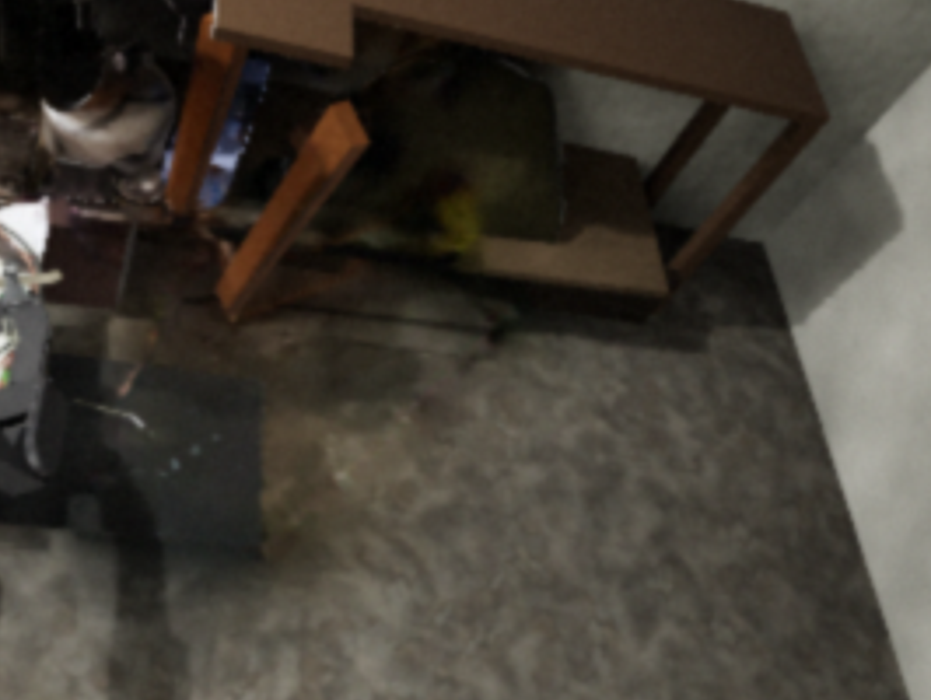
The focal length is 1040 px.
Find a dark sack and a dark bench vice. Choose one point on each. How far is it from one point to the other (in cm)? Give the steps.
Dark sack: pixel (446, 131), depth ~ 258.6 cm
Dark bench vice: pixel (1, 148), depth ~ 223.7 cm
Offset across the image ~ 98.5 cm
Depth offset = 258.6 - 223.7 = 34.9 cm
Distance = sqrt(offset across the image**2 + depth offset**2) = sqrt(98.5**2 + 34.9**2) = 104.5 cm
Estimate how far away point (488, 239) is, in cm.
274.8
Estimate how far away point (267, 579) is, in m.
2.288
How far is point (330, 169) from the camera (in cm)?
222.0
